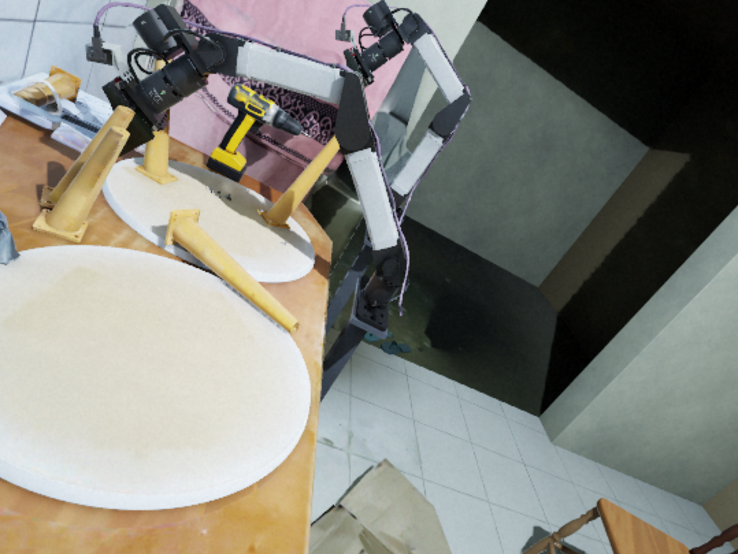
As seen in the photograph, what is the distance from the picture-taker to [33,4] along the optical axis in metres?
1.05

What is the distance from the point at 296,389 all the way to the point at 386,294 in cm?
36.8

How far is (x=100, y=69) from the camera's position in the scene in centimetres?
146.3

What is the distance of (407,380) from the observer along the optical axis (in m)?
2.32

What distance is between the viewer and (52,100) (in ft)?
3.38

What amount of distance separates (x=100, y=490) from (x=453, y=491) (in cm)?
165.0

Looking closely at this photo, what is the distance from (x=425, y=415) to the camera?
2151 millimetres

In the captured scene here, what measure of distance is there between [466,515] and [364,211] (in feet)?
4.56

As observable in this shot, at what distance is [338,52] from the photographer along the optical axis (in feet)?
5.25

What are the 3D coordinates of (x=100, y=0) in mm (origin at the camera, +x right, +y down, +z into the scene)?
(-702, -723, 1292)

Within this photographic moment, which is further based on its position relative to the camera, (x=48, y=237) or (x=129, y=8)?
(x=129, y=8)

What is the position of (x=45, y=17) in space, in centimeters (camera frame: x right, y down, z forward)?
(-71.9, -57.8, 110.4)

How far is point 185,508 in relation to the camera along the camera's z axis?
1.512ft

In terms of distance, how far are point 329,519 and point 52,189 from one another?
1.12 m

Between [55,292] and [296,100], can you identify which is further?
[296,100]

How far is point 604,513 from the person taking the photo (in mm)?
1450

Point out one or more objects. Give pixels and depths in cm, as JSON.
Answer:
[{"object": "yellow leg", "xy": [77, 208], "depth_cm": 70.3}, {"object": "large round tabletop", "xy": [82, 361], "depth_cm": 52.5}, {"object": "white elongated block", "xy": [3, 96], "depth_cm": 91.6}]

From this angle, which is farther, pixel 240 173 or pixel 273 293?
pixel 240 173
